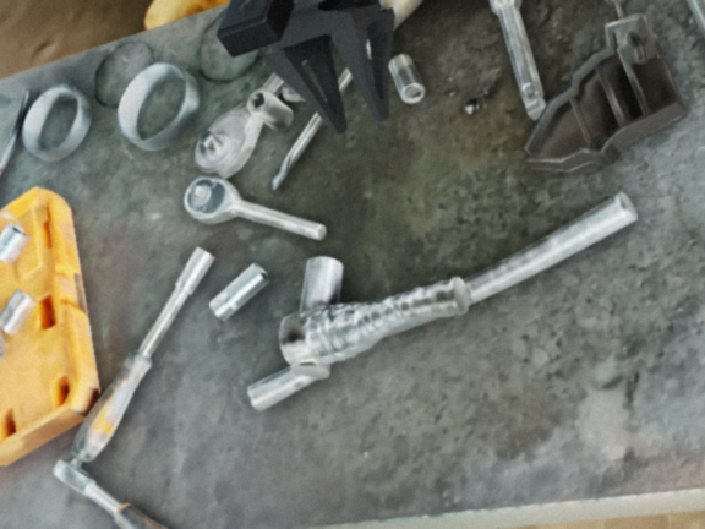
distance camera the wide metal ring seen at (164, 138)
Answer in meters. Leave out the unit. 1.34
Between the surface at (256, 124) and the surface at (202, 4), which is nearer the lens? surface at (256, 124)
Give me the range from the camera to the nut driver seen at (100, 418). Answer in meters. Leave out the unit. 1.24
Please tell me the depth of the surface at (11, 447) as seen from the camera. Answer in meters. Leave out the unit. 1.28
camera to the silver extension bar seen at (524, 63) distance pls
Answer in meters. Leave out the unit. 1.14
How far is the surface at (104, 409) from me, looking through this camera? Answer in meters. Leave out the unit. 1.24
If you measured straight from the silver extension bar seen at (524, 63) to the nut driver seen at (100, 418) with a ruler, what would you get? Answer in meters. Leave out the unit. 0.45
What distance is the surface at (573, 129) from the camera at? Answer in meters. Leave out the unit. 1.10
